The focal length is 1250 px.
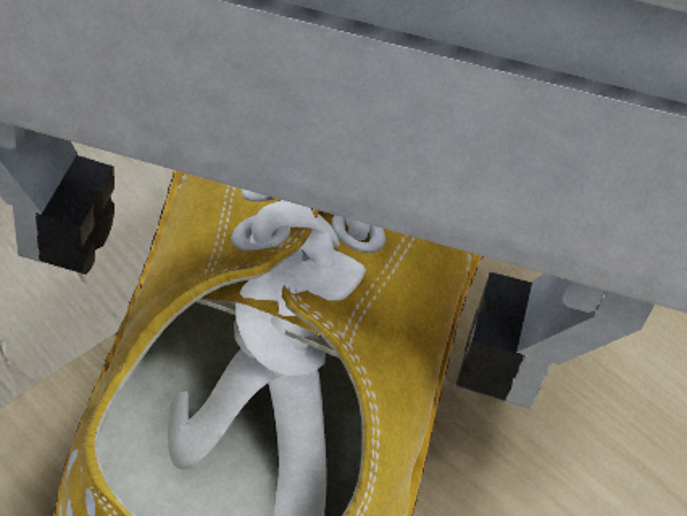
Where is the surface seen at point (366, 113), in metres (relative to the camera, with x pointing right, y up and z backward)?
(0.003, 0.021, -0.186)

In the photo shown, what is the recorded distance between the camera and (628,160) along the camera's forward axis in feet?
0.59

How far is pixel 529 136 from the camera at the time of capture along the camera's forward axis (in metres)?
0.18

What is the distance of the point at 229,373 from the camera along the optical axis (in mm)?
245

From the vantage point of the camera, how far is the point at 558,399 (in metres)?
0.30

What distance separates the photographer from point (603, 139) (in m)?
0.18

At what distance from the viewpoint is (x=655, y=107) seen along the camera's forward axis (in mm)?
174

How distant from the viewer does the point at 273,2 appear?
0.18 m

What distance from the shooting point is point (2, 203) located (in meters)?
0.53

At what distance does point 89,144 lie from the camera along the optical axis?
0.679 feet
